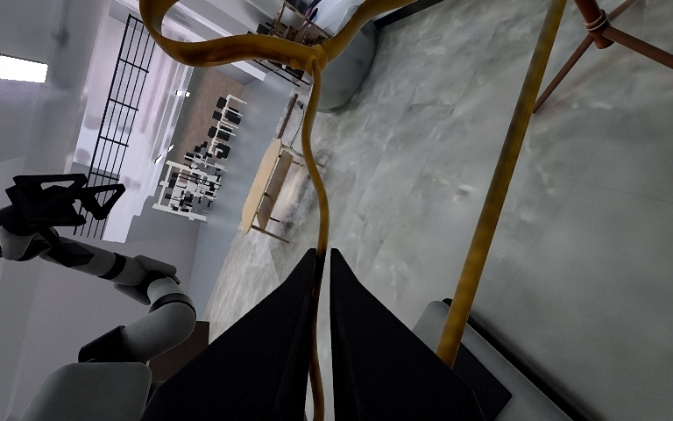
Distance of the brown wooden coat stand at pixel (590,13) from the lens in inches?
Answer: 26.9
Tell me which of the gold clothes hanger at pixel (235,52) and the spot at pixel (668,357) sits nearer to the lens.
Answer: gold clothes hanger at pixel (235,52)
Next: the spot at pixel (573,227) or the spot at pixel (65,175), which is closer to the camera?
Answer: spot at pixel (65,175)
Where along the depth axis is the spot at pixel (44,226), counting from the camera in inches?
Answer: 17.0
